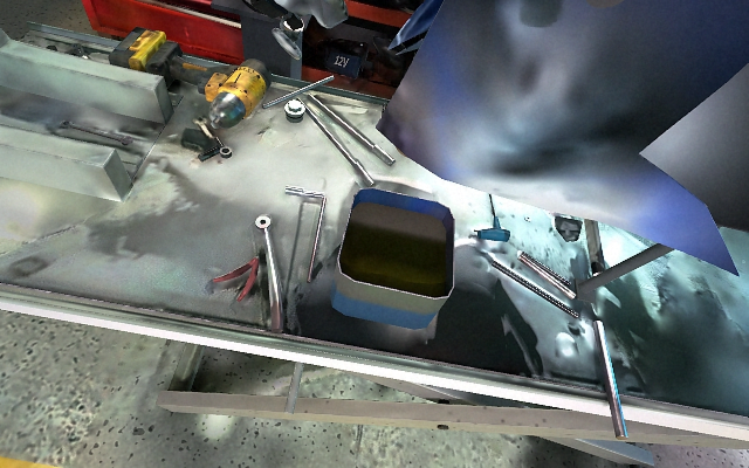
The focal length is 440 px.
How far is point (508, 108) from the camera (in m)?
0.36
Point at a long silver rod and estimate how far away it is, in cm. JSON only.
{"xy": [376, 150], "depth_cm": 84.9}
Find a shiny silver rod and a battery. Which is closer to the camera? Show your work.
Shiny silver rod: pixel (618, 422), depth ≈ 60.6 cm
Battery: pixel (354, 56), depth ≈ 185.6 cm
Comparison: 60.6 < 185.6
Closer: shiny silver rod
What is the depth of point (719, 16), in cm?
28.2
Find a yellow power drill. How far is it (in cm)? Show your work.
Location: (233, 102)
Edges: (132, 29), (256, 106)
Apparent span = √((256 - 132)² + (106 - 29)²) = 146 px
Physical span ≈ 28.7 cm
Depth = focal length · physical span / apparent span = 440 · 28.7 / 146 = 86.5 cm
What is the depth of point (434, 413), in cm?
94.6
